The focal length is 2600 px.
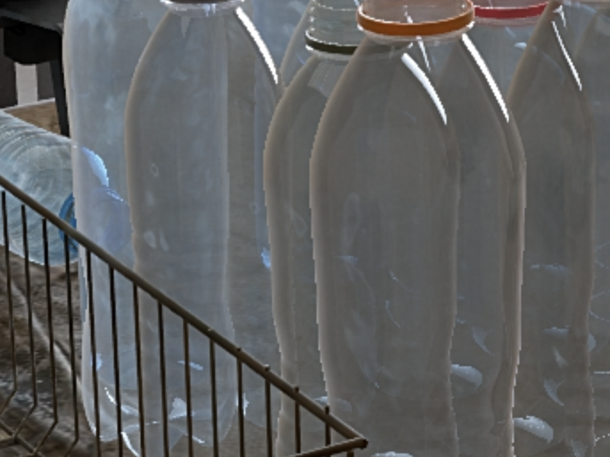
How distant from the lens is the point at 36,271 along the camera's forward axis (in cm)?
123.8

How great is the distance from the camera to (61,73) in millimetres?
1285

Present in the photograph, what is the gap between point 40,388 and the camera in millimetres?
1108

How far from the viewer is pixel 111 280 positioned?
96.1cm

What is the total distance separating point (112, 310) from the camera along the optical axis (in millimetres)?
965
